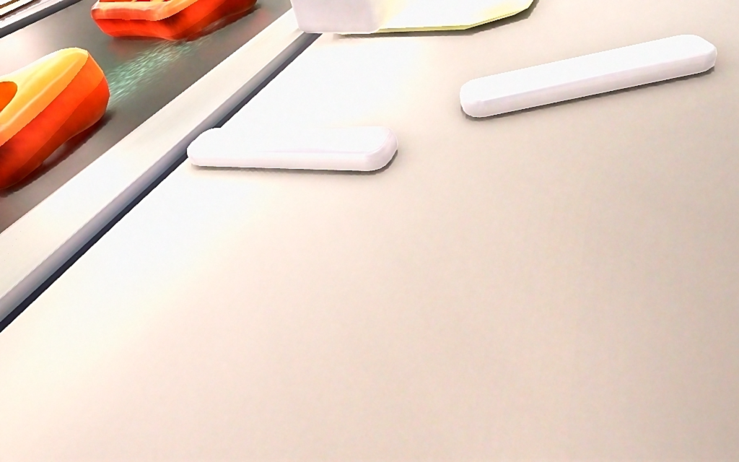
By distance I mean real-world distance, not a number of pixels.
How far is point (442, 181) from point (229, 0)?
0.285 m

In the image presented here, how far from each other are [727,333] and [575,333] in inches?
1.09

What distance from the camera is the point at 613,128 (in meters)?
0.157

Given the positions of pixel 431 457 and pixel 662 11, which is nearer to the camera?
pixel 431 457

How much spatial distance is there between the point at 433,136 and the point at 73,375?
132 millimetres

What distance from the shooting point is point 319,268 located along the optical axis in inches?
5.37

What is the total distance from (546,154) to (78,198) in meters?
0.177

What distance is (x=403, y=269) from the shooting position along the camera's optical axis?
0.129 m

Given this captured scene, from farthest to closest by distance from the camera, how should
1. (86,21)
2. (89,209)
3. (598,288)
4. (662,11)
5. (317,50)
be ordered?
(86,21) → (317,50) → (662,11) → (89,209) → (598,288)

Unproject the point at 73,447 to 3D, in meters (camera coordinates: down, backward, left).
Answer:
(0.048, -0.109, 0.065)

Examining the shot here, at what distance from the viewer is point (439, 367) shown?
0.105 metres

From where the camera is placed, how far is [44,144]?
0.747 ft

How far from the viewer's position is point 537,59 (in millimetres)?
207

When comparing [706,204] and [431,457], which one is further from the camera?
[706,204]

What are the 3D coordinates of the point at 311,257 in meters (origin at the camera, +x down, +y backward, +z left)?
(0.008, -0.141, 0.017)

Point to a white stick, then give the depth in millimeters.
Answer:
(589, 81), 171 millimeters

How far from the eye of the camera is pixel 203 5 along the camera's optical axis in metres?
0.348

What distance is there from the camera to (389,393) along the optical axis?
0.103 metres
